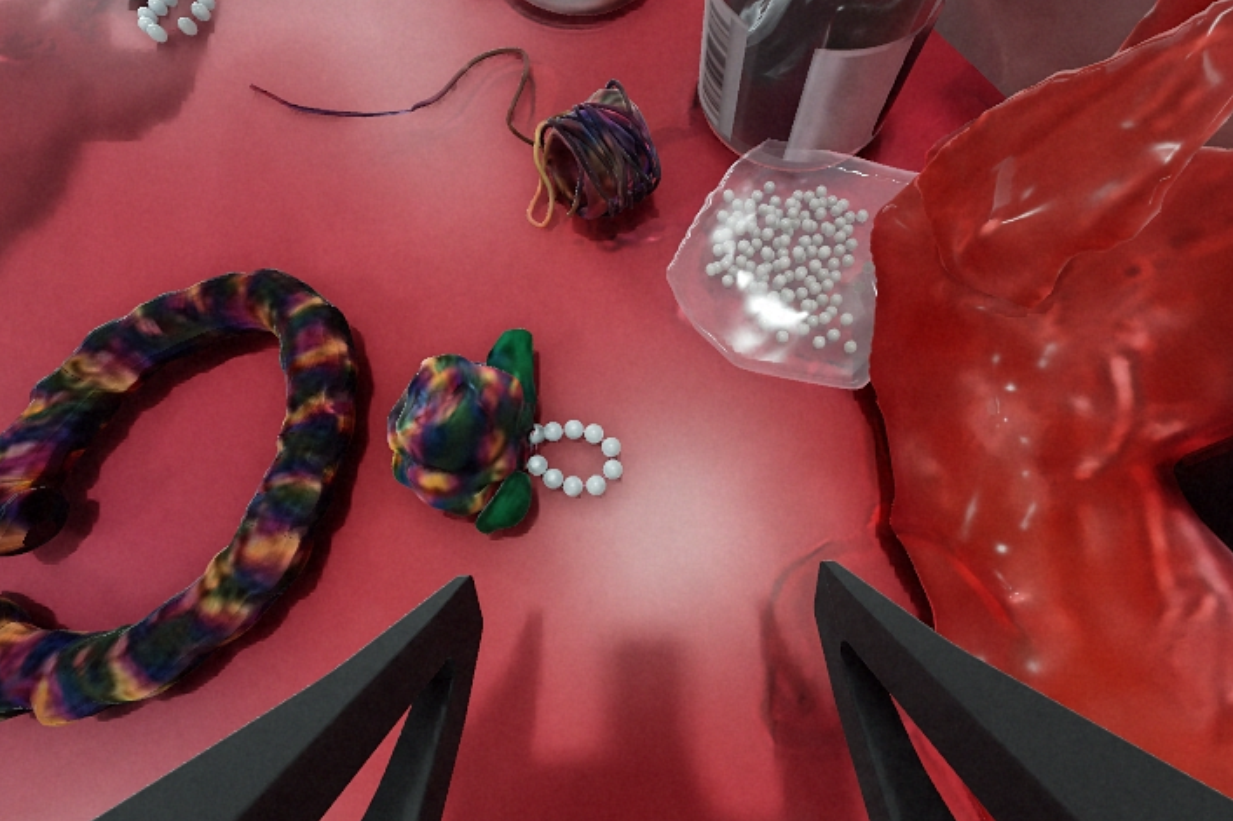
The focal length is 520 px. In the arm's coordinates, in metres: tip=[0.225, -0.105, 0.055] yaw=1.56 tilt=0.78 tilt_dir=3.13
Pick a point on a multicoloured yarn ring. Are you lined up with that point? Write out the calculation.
Multicoloured yarn ring: pixel (166, 637)
Spot straight below the gripper: (652, 587)
Gap right in the picture: about -0.139 m
Gap up in the picture: about -0.008 m
Picture right, in the arm's axes = (cos(yaw), sin(yaw)) = (cos(1.56), sin(1.56)) = (0.011, 1.000)
Picture up, in the arm's axes = (-sin(yaw), cos(yaw)) = (-1.000, 0.011)
Move = gap right * picture right + gap up * picture up = -0.139 * (0.011, 1.000) + (-0.008) * (-1.000, 0.011) = (0.006, -0.139) m
New position = tip + move = (0.225, -0.105) + (0.006, -0.139) = (0.231, -0.244) m
Distance to move = sqrt(0.006^2 + (-0.139)^2) = 0.139 m
Lined up (within 0.02 m)? 0.139 >= 0.02, so no
